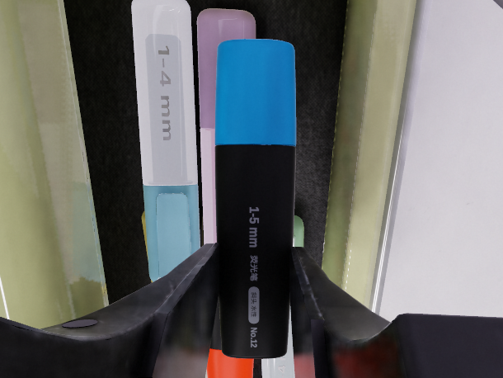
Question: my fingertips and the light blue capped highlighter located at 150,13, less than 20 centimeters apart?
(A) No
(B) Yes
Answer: (B)

